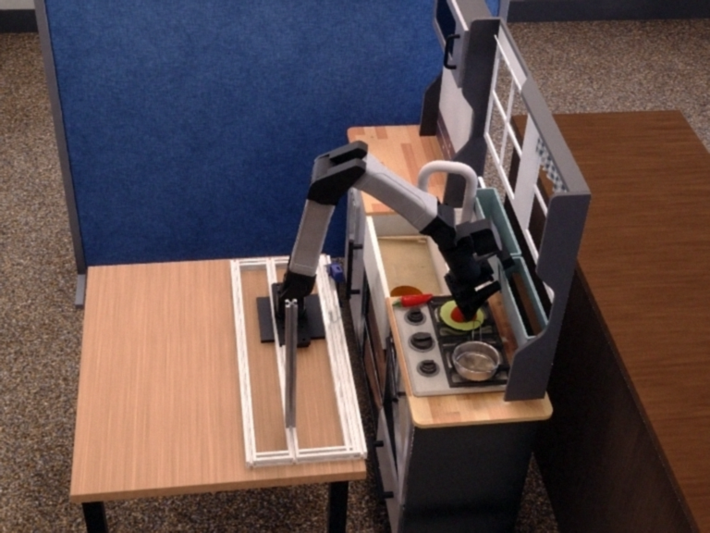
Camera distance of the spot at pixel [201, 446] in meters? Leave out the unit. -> 2.06
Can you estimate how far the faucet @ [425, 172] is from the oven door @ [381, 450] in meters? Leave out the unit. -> 0.71
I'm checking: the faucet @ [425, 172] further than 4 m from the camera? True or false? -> False.
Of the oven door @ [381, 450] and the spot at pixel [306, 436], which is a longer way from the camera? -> oven door @ [381, 450]
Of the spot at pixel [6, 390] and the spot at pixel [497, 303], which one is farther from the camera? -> spot at pixel [6, 390]
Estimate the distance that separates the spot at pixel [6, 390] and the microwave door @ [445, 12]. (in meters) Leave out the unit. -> 1.53
